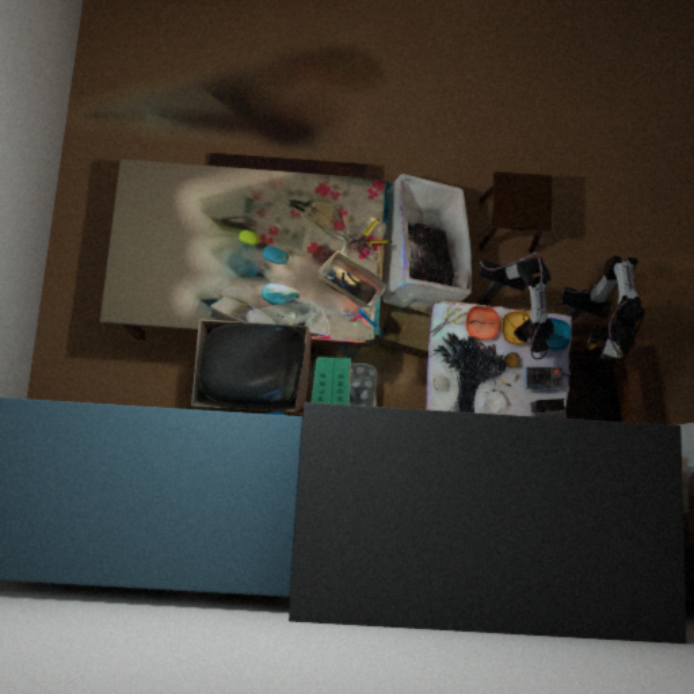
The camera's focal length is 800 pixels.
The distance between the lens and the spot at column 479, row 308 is 350 centimetres.
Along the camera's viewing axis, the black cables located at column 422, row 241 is 382 centimetres out.
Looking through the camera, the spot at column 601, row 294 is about 332 centimetres away.
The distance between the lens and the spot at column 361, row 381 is 373 centimetres.
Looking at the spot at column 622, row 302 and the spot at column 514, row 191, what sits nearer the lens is the spot at column 622, row 302.
